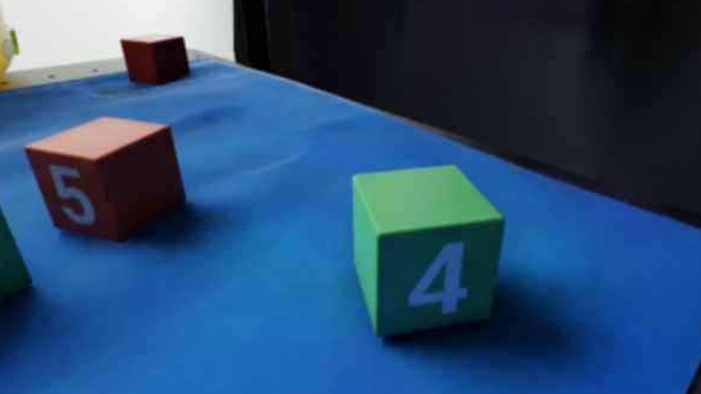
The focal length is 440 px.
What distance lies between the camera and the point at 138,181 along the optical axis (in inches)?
5.64

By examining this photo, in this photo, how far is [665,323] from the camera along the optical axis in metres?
0.108

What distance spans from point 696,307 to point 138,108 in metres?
0.264

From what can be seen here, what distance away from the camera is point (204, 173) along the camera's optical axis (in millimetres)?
185

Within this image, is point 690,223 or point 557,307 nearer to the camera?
point 557,307

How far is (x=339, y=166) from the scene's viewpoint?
0.189 m

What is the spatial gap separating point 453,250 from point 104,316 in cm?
8.9

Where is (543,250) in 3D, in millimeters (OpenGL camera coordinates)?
(61, -17, -136)

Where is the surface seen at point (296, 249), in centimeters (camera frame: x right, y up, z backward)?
(-1.7, -1.6, -14.0)

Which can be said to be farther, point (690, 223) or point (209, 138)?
point (209, 138)

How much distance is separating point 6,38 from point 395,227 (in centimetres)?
35.3

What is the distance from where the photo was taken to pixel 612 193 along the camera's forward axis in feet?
0.553

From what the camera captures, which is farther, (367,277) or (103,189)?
(103,189)

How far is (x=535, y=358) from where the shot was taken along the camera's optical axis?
10.1cm

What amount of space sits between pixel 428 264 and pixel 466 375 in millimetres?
26

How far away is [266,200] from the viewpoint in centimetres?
16.4

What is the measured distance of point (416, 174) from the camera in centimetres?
11.5
